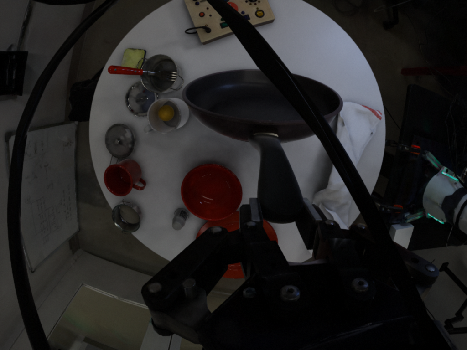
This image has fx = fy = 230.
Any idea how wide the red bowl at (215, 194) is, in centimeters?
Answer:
16.2 centimeters
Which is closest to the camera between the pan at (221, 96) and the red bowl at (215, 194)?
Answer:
the pan
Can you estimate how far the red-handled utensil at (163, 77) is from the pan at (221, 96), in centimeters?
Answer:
16.0 centimeters
